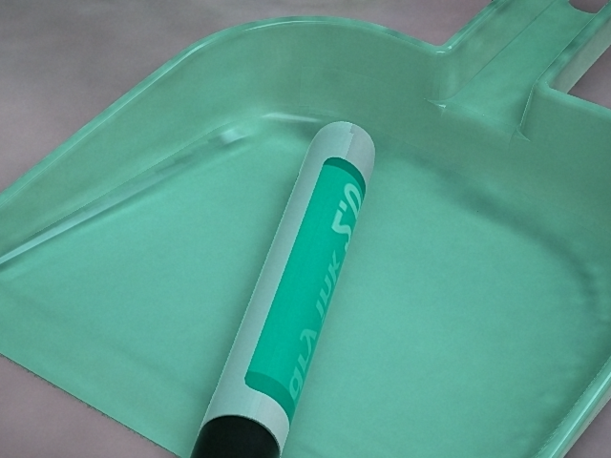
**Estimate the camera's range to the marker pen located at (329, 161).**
38.2 centimeters.

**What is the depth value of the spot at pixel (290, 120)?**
42.3 centimeters.

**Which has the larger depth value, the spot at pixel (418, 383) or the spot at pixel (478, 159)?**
The spot at pixel (478, 159).

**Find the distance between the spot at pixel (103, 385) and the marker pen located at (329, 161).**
7.8 centimeters.

